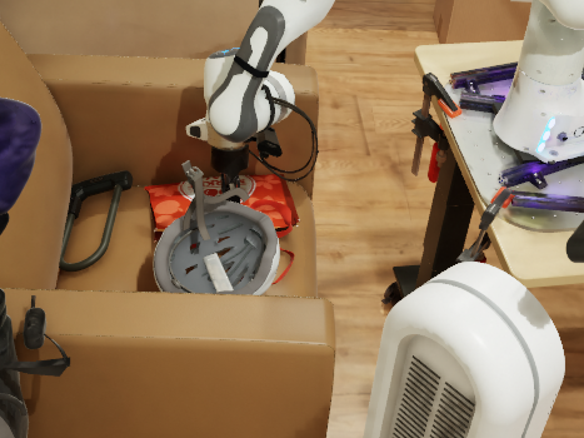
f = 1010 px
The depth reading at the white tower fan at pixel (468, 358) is 4 feet.
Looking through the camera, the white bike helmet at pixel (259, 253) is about 6 feet away.
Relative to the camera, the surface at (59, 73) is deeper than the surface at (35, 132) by 2 feet.
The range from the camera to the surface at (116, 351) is 5 feet.
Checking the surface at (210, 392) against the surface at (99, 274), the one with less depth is the surface at (210, 392).
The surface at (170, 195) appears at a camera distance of 7 feet.
